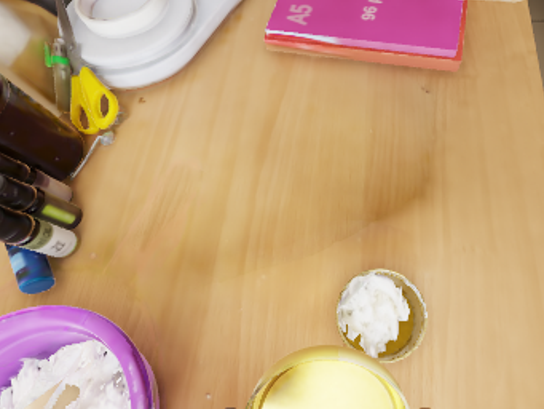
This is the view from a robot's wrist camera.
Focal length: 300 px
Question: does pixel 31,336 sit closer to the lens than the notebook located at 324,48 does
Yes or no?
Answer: Yes.

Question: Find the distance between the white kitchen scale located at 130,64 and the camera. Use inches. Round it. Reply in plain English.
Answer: Roughly 14 in.

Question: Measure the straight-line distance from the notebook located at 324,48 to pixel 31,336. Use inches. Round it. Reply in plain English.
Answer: Around 14 in, point to point.

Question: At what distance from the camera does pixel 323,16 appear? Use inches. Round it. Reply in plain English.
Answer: Depth: 13 in.

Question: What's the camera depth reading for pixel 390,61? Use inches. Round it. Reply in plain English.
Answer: 12 in from the camera.

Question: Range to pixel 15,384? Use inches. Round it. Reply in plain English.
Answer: Pixel 15,384 sits about 10 in away.

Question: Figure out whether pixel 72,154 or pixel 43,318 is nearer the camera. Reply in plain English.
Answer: Going with pixel 43,318.

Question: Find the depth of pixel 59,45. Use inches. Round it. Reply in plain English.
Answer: Pixel 59,45 sits about 15 in away.

